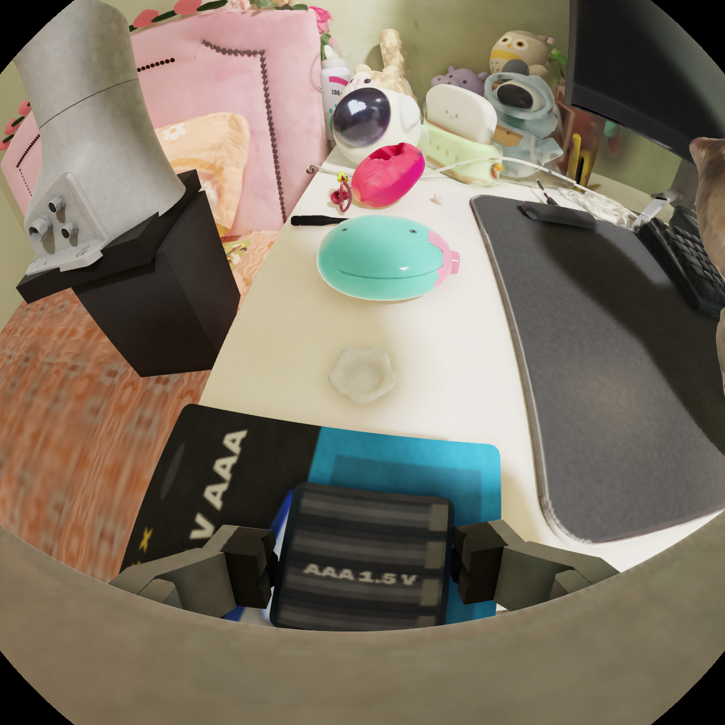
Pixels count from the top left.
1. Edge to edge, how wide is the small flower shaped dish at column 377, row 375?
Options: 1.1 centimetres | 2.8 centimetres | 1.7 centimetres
2.8 centimetres
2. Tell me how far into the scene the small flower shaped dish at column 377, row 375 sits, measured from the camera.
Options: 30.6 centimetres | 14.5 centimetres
14.5 centimetres
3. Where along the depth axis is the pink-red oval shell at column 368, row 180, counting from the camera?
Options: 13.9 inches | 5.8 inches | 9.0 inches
9.0 inches
